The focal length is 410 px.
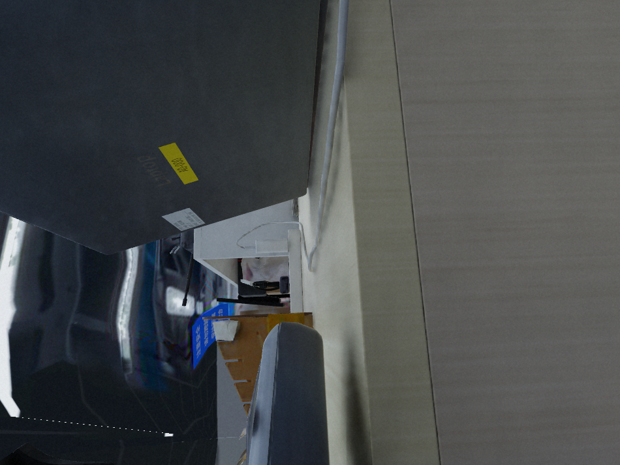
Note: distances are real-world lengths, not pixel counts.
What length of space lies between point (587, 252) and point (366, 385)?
0.107 metres

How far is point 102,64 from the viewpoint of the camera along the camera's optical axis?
20.4cm

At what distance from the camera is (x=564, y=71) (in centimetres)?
19.0

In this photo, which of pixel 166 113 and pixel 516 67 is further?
pixel 166 113

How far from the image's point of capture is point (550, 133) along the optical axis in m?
0.183

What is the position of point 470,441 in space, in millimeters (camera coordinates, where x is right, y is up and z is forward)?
(60, -78, 153)

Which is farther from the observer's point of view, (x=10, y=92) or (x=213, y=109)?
(x=213, y=109)

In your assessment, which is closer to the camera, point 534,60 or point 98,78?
point 534,60

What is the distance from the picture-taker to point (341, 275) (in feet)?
0.722

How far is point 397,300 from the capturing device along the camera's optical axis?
163 mm

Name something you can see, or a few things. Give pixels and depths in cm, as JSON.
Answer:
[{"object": "light grey cable", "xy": [336, 89], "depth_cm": 18.6}, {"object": "white power strip", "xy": [293, 263], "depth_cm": 85.3}, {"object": "grey card reader", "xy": [288, 446], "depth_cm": 13.9}, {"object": "white charger", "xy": [266, 243], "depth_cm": 84.8}]

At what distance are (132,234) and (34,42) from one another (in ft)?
0.938

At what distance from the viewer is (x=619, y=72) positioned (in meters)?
0.191

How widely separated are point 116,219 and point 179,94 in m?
0.193

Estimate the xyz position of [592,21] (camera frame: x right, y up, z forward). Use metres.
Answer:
(0.136, 0.102, 0.197)

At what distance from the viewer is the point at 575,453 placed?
0.505 feet

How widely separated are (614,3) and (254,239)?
835 millimetres

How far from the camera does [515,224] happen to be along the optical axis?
0.173 metres
